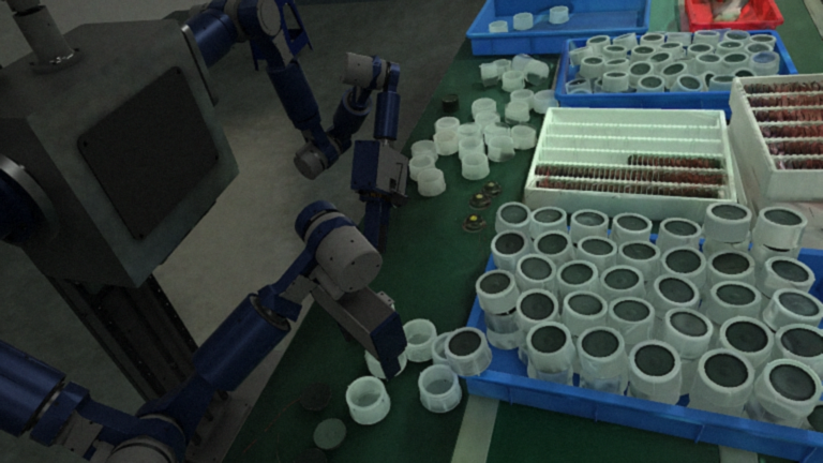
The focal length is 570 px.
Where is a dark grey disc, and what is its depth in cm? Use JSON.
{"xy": [313, 392], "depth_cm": 93.6}
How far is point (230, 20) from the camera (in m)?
1.005
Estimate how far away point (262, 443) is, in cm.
89.8
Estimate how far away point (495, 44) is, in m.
1.840
